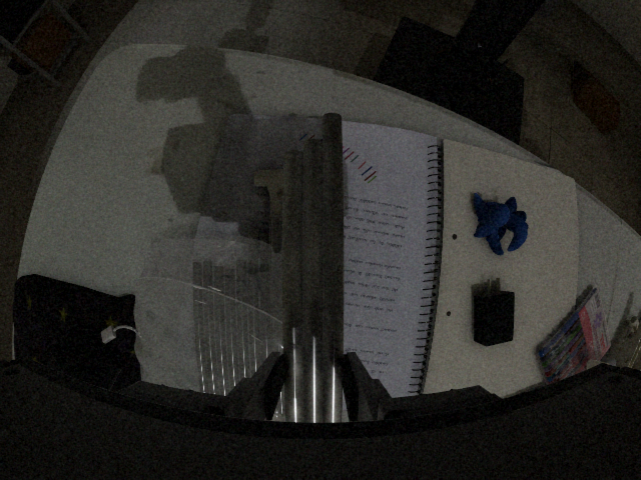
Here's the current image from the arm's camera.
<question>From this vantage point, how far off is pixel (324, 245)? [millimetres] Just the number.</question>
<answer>127</answer>
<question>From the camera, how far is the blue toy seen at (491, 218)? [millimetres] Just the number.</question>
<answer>246</answer>
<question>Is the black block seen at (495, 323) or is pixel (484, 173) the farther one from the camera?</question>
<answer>pixel (484, 173)</answer>
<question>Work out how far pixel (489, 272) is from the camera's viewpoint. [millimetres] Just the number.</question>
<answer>272</answer>
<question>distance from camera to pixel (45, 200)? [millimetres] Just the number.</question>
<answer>284</answer>
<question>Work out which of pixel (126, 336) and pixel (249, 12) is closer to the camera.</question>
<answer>pixel (126, 336)</answer>
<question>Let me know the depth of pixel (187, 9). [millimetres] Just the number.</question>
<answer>1196</answer>
